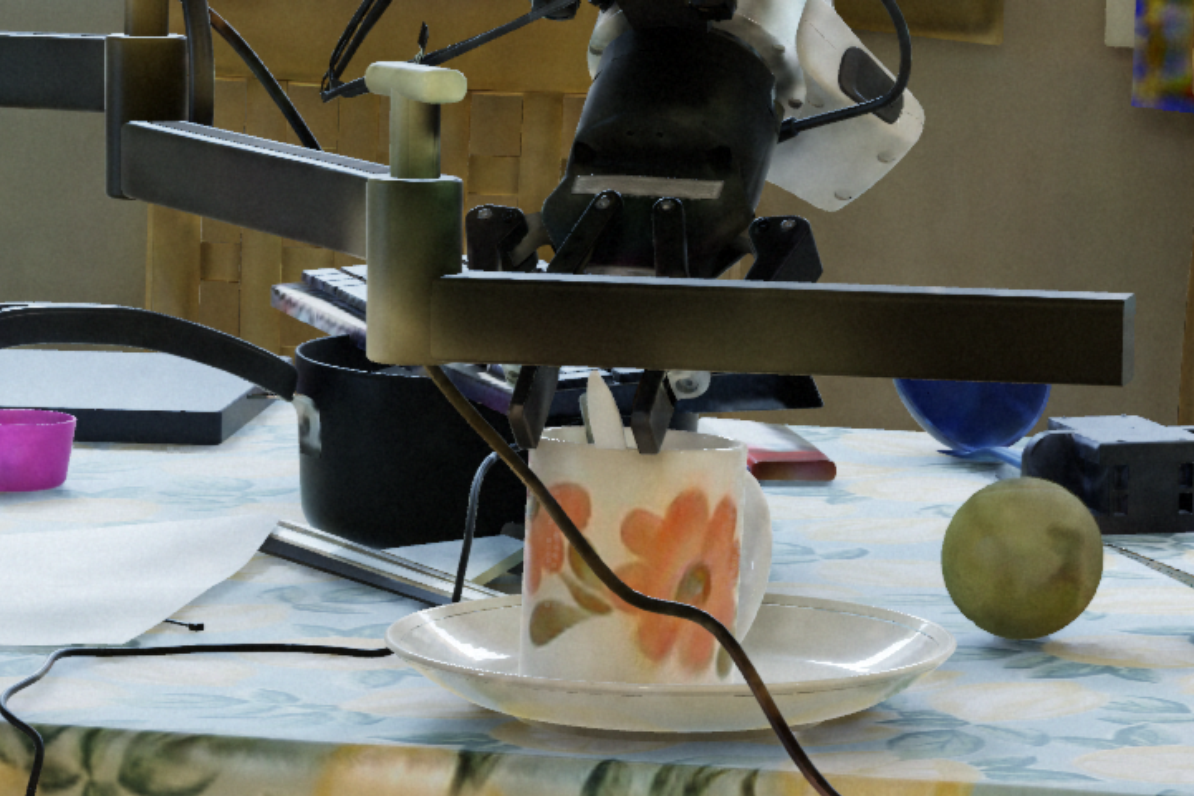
Q1. Which would the camera see as farther away: the white plate near x=681, y=712 or the white paper near x=62, y=589?
A1. The white paper.

Q2. What's the actual width across the green fruit near x=1024, y=571, in centimeters?
A2. ~7 centimeters.

Q3. Tell me the distance from the camera to the green fruit near x=1024, y=571. (Unit: centimeters)
A3. ~242 centimeters.

Q4. Please compute the straight-line distance between the white plate near x=681, y=712 and the green fruit near x=1024, y=571. (Unit: centimeters)
A4. ~28 centimeters.

